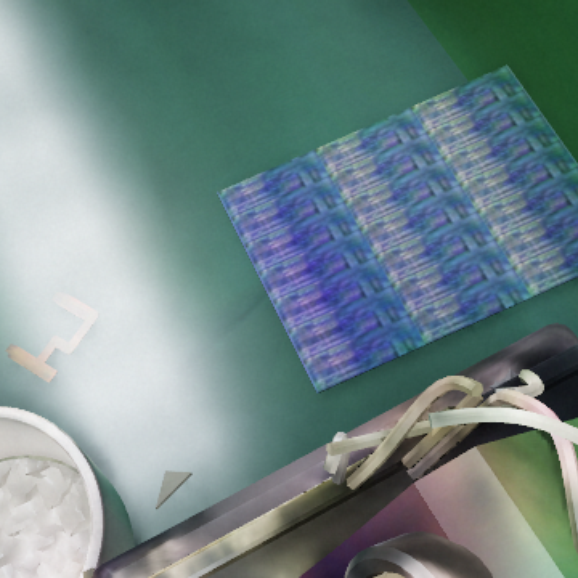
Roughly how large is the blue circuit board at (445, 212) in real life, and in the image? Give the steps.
Real size ≈ 13.4 cm
Edges: (266, 293), (572, 156)
Size in pixels = √((572 − 266)² + (293 − 156)²) = 335 px
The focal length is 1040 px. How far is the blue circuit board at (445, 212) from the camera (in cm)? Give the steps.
Distance = focal length × real size / size in pixels = 1040 × 13.4 / 335 = 41.6 cm
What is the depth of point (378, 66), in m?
0.448
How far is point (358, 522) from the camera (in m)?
0.267
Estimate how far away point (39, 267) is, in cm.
43.2
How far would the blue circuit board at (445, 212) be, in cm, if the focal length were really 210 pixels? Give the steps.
Distance = focal length × real size / size in pixels = 210 × 13.4 / 335 = 8.4 cm
